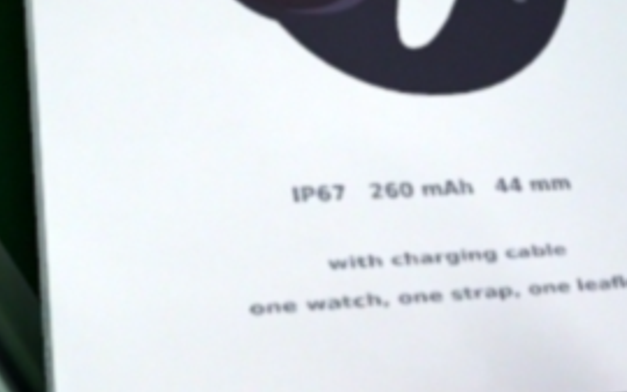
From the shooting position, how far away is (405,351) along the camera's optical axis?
129mm

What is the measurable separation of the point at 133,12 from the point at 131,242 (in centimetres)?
3.2

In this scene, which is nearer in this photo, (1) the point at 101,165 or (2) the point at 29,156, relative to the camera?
(1) the point at 101,165

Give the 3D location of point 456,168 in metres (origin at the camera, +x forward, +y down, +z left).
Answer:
(0.141, -0.004, -0.019)

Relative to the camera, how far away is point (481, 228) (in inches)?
5.45

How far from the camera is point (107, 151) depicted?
0.130 metres

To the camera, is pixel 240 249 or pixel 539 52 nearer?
pixel 240 249

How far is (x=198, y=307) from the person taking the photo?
0.410ft

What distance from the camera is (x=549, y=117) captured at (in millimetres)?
148

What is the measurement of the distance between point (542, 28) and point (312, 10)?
0.034 meters

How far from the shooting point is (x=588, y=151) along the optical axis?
147 mm

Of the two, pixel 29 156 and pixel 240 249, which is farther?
pixel 29 156

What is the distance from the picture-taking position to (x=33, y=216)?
0.489 feet

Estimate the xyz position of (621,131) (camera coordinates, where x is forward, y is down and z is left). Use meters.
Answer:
(0.150, -0.009, -0.042)

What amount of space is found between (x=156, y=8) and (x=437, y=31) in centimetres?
3.9

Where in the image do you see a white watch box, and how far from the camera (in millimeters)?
(447, 196), 139 millimeters

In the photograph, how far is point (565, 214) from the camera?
14.2 centimetres

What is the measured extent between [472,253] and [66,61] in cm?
5.6
